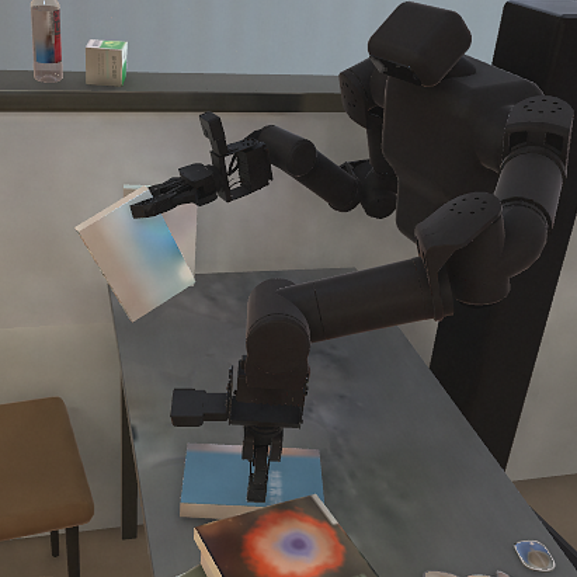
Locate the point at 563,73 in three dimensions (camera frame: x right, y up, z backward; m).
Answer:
(0.457, 0.357, -1.420)

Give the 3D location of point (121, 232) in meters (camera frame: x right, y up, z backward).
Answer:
(-0.309, 0.104, -1.556)

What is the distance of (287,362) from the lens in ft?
3.195

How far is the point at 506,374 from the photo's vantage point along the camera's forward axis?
67.96 inches

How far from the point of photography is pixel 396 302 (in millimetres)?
988

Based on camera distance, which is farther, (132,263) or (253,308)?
(132,263)

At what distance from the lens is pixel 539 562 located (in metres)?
1.251

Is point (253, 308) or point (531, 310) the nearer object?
point (253, 308)

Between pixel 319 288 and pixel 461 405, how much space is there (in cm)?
83.8

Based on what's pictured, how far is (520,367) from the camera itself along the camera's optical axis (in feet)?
5.699

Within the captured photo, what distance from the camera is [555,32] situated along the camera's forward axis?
138.2 cm

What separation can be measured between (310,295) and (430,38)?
0.518 meters

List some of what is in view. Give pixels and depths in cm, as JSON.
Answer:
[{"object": "white book", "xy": [162, 271], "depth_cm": 163.8}, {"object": "brown chair", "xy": [4, 469], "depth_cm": 171.2}]

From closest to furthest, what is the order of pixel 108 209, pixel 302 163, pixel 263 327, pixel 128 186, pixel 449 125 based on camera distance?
pixel 263 327 → pixel 449 125 → pixel 108 209 → pixel 302 163 → pixel 128 186

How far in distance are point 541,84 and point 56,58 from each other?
37.24 inches

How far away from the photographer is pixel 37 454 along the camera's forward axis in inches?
69.40

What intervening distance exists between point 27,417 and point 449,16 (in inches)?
48.29

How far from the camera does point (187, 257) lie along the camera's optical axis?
187.5 centimetres
